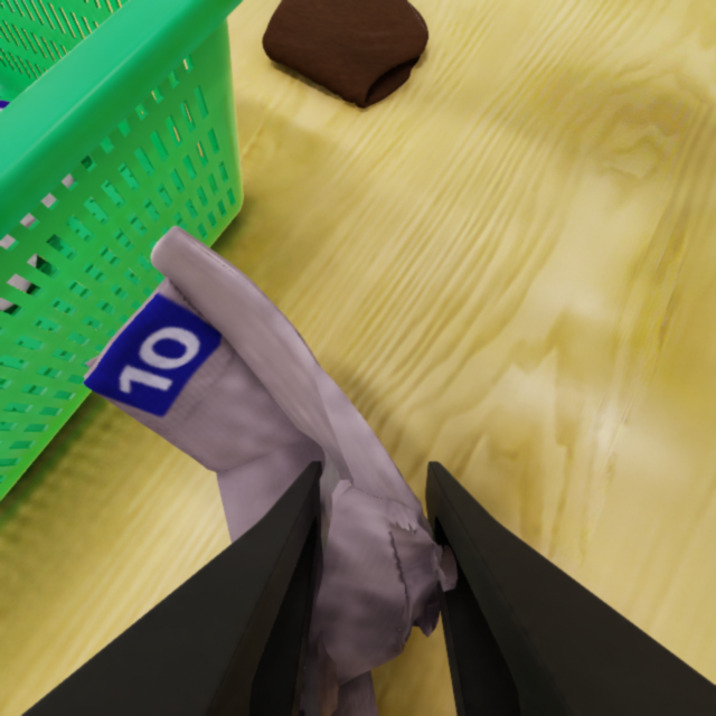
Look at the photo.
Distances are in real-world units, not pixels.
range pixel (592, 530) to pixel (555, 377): 6.3cm.
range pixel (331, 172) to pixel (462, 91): 10.1cm.
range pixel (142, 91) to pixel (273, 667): 13.4cm.
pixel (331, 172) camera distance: 21.1cm.
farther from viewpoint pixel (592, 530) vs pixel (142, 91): Pixel (592, 530).
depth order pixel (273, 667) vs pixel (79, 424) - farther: Pixel (79, 424).
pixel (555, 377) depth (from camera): 16.7cm.
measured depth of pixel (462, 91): 22.9cm.
